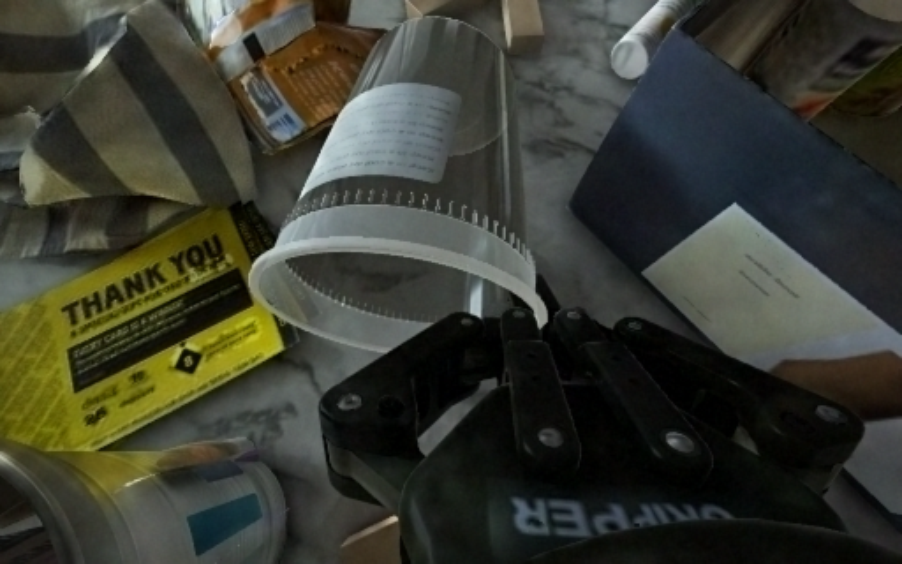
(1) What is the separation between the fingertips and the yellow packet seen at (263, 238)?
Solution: 160 mm
